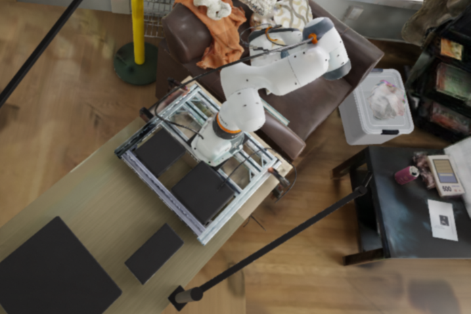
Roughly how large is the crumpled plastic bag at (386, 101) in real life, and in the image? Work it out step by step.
Physical size ≈ 22.7 cm
Edges: (371, 94), (405, 111)
Apparent size = √((405 - 371)² + (111 - 94)²) = 38 px
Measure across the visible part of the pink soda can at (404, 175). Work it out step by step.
Physical size ≈ 12.3 cm
Edges: (396, 180), (418, 169)
Apparent size = √((418 - 396)² + (180 - 169)²) = 25 px
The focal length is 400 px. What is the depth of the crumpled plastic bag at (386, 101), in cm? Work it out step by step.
Distance from the camera = focal length · physical size / apparent size = 400 · 22.7 / 38 = 238.9 cm
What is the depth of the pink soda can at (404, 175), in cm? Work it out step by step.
Distance from the camera = focal length · physical size / apparent size = 400 · 12.3 / 25 = 196.8 cm
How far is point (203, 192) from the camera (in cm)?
152.9
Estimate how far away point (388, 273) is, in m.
2.290
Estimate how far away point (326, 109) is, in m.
2.151
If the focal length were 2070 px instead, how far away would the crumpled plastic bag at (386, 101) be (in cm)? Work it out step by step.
Distance from the camera = focal length · physical size / apparent size = 2070 · 22.7 / 38 = 1236.6 cm
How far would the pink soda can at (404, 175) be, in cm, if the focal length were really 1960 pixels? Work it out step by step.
Distance from the camera = focal length · physical size / apparent size = 1960 · 12.3 / 25 = 964.3 cm
